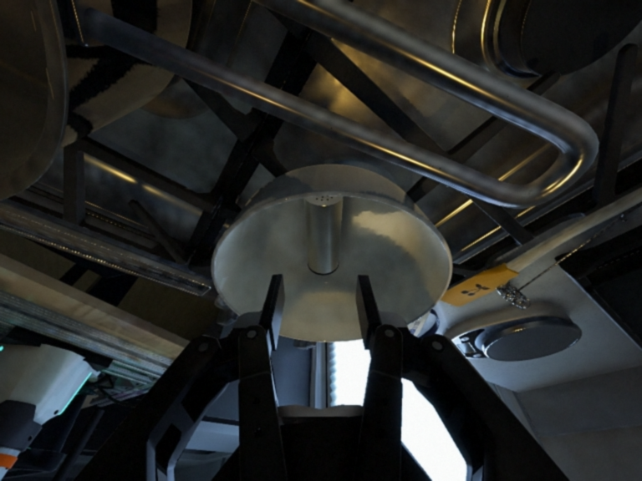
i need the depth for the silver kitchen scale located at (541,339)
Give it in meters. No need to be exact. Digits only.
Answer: 0.39
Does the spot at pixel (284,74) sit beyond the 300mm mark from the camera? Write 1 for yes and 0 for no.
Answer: 0
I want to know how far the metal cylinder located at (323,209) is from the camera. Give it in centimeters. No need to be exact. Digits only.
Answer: 17
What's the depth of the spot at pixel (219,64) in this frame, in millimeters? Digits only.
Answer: 64
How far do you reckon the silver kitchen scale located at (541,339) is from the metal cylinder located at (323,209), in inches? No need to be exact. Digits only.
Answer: 18
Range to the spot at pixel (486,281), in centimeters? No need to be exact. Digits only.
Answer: 33
